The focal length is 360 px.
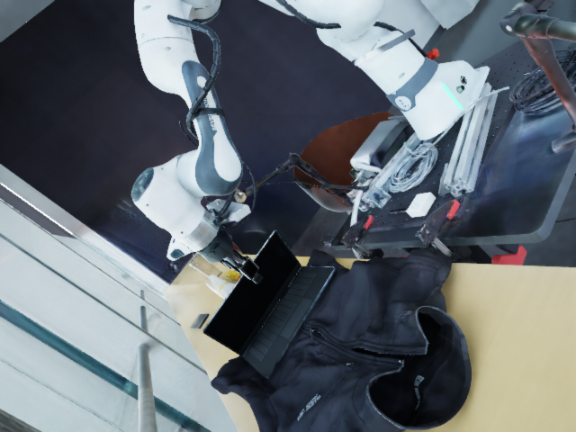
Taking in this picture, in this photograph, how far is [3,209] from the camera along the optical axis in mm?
2046

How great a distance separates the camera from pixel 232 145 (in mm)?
706

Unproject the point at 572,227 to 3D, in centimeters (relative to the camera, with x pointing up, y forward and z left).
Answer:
(-4.2, 136.3, -106.6)

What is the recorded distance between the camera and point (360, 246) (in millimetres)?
907

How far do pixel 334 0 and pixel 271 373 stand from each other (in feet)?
2.567

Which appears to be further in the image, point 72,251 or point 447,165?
point 72,251

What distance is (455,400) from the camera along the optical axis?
433mm

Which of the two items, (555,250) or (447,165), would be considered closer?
(447,165)

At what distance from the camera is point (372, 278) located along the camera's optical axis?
676 millimetres

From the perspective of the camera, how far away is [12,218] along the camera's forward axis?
2.058m

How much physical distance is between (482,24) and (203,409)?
176.3 centimetres

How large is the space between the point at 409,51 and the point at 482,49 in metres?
0.531

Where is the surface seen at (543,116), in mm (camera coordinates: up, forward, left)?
(185, 678, -475)

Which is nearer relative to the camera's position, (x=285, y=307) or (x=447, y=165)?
(x=447, y=165)

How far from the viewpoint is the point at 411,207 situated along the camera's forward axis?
76.2 centimetres

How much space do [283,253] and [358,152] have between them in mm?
374

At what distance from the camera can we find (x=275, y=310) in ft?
3.296
